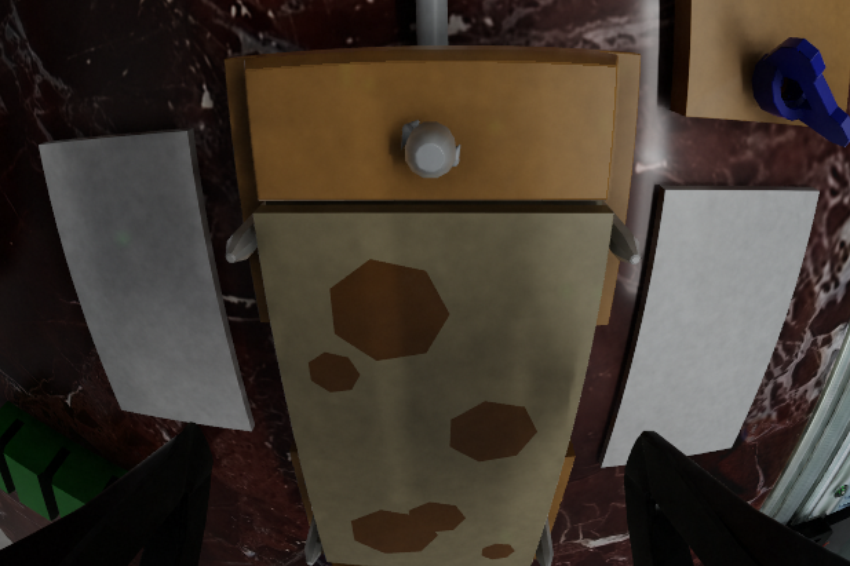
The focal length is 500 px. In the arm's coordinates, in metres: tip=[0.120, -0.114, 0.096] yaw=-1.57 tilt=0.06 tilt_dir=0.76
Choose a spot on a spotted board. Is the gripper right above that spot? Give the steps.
Spotted board: at (412, 395)
Spot straight below the gripper: (421, 392)
Offset right in the image ≈ -0.003 m
Offset up in the image ≈ -0.001 m
Image right, in the arm's axes = (cos(yaw), sin(yaw)) = (cos(-1.57), sin(-1.57)) = (0.001, -1.000)
Image up, in the arm's axes = (-sin(yaw), cos(yaw)) = (1.000, 0.001)
Move = offset right * image right + offset up * image up = -0.003 * (0.001, -1.000) + (-0.001) * (1.000, 0.001) = (-0.001, 0.003) m
Target = tip + move = (0.120, -0.114) + (-0.001, 0.003) = (0.119, -0.111) m
Length of the move = sqrt((-0.001)^2 + 0.003^2) = 0.003 m
Lined up (within 0.02 m)? 0.003 < 0.02, so yes
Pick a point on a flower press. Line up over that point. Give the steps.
Flower press: at (335, 127)
Spot straight below the gripper: (421, 392)
Offset right in the image ≈ -0.016 m
Offset up in the image ≈ 0.065 m
Image right, in the arm's axes = (cos(yaw), sin(yaw)) = (cos(-1.57), sin(-1.57)) = (0.001, -1.000)
Image up, in the arm's axes = (-sin(yaw), cos(yaw)) = (1.000, 0.001)
Move = offset right * image right + offset up * image up = -0.016 * (0.001, -1.000) + 0.065 * (1.000, 0.001) = (0.065, 0.016) m
Target = tip + move = (0.120, -0.114) + (0.065, 0.016) = (0.185, -0.098) m
Length of the move = sqrt(0.065^2 + 0.016^2) = 0.067 m
Lined up to begin with (within 0.02 m)? 0.067 >= 0.02, so no
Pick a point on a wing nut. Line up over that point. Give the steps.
Wing nut: at (819, 106)
Spot straight below the gripper: (421, 392)
Offset right in the image ≈ 0.119 m
Offset up in the image ≈ 0.071 m
Image right, in the arm's axes = (cos(yaw), sin(yaw)) = (cos(-1.57), sin(-1.57)) = (0.001, -1.000)
Image up, in the arm's axes = (-sin(yaw), cos(yaw)) = (1.000, 0.001)
Move = offset right * image right + offset up * image up = 0.119 * (0.001, -1.000) + 0.071 * (1.000, 0.001) = (0.071, -0.119) m
Target = tip + move = (0.120, -0.114) + (0.071, -0.119) = (0.191, -0.233) m
Length of the move = sqrt(0.071^2 + (-0.119)^2) = 0.139 m
Lined up to begin with (within 0.02 m)? 0.139 >= 0.02, so no
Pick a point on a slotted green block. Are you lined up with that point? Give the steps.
Slotted green block: at (37, 464)
Spot straight below the gripper: (421, 392)
Offset right in the image ≈ -0.229 m
Offset up in the image ≈ -0.127 m
Image right, in the arm's axes = (cos(yaw), sin(yaw)) = (cos(-1.57), sin(-1.57)) = (0.001, -1.000)
Image up, in the arm's axes = (-sin(yaw), cos(yaw)) = (1.000, 0.001)
Move = offset right * image right + offset up * image up = -0.229 * (0.001, -1.000) + (-0.127) * (1.000, 0.001) = (-0.127, 0.229) m
Target = tip + move = (0.120, -0.114) + (-0.127, 0.229) = (-0.007, 0.115) m
Length of the move = sqrt((-0.127)^2 + 0.229^2) = 0.262 m
Lined up (within 0.02 m)? 0.262 >= 0.02, so no
